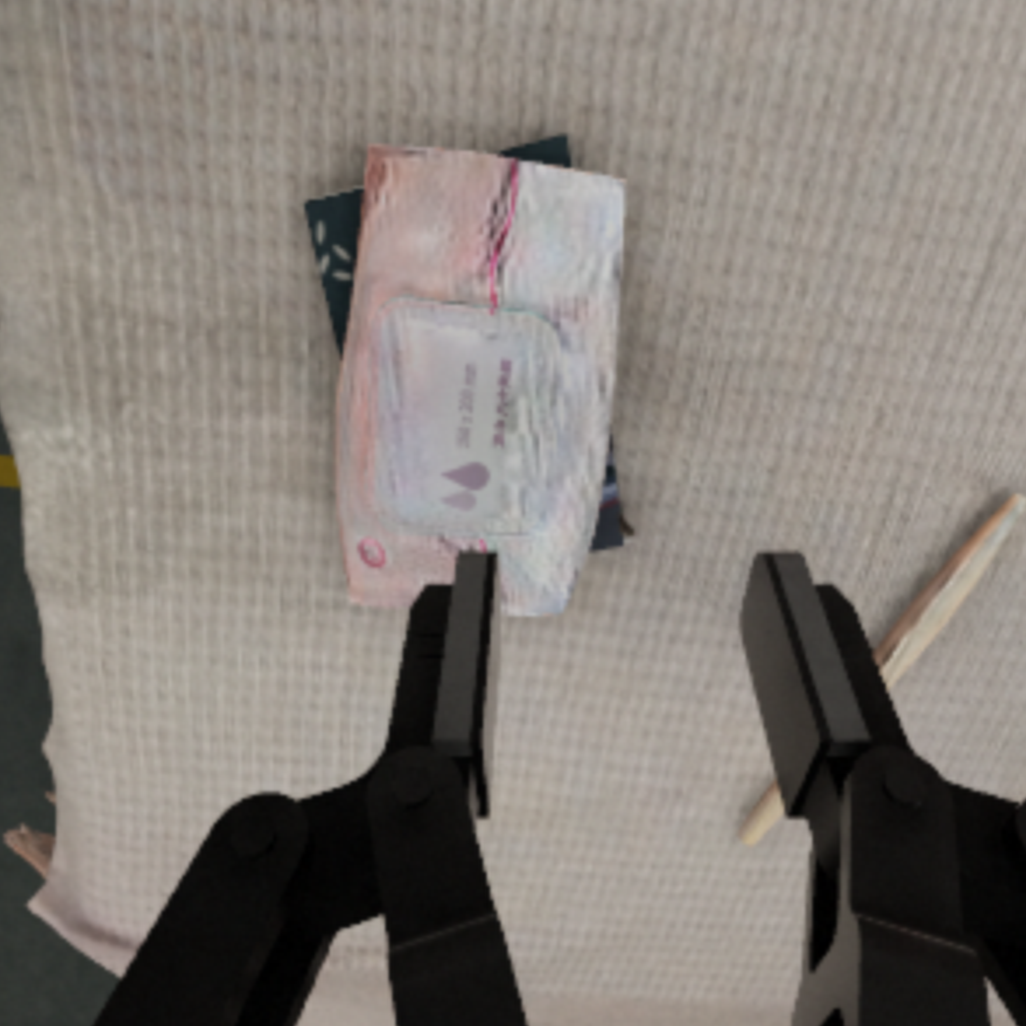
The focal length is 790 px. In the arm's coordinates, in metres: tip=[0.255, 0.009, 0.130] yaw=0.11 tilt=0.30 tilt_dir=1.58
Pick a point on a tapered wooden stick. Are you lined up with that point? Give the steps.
Tapered wooden stick: pixel (943, 590)
Where the gripper would land: (570, 356)
Offset right in the image ≈ 0.171 m
Offset up in the image ≈ -0.116 m
Image right, in the arm's axes = (cos(yaw), sin(yaw)) = (cos(0.11), sin(0.11)) = (0.994, 0.110)
Image up, in the arm's axes = (-sin(yaw), cos(yaw)) = (-0.110, 0.994)
Move = offset right × image right + offset up × image up = 0.171 × (0.994, 0.110) + (-0.116) × (-0.110, 0.994) = (0.183, -0.096) m
New position = tip + move = (0.255, 0.009) + (0.183, -0.096) = (0.438, -0.087) m
Length of the move = √(0.183² + (-0.096)²) = 0.207 m
Lined up (within 0.02 m)? 0.207 ≥ 0.02, so no
